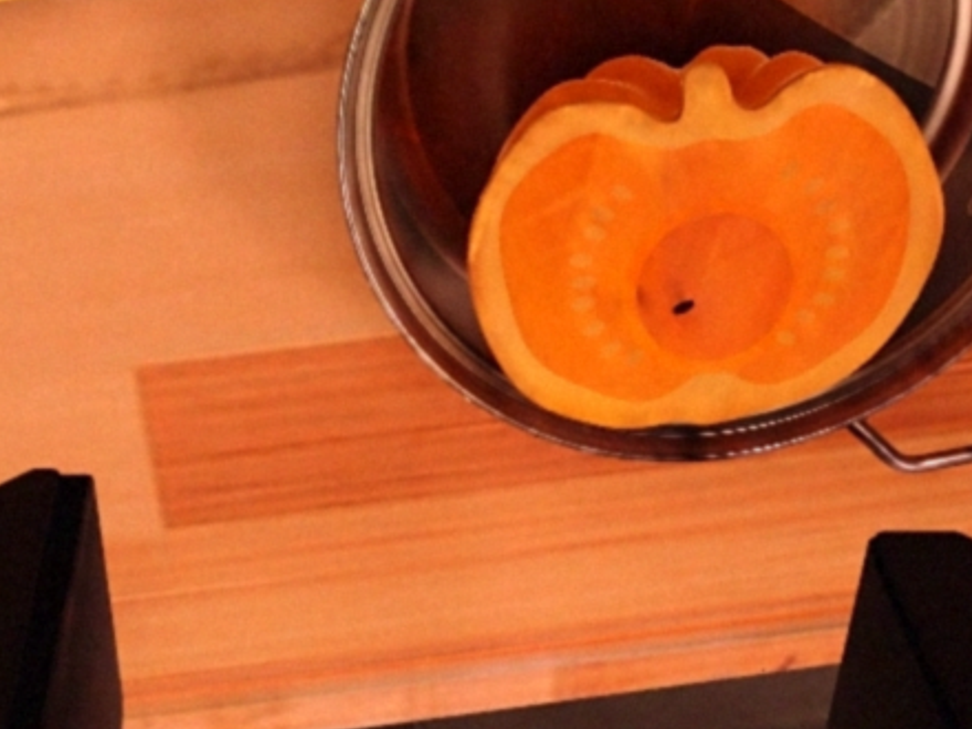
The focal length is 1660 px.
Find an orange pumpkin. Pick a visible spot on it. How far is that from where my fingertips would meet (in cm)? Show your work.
Where the fingertips would meet: at (478, 614), depth ≈ 12.0 cm
Orange pumpkin: at (749, 206), depth ≈ 21.2 cm
Ahead = object depth - fingertip depth = 21.2 - 12.0 = 9.2 cm
Right of the fingertips ≈ 3.9 cm
Down from the fingertips ≈ -4.0 cm
Total distance = √(ahead² + right² + down²) = √(9.2² + 3.9² + (-4.0)²) = 10.8 cm
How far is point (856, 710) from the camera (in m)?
0.116
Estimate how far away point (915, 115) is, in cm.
24.0
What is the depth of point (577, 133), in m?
0.205
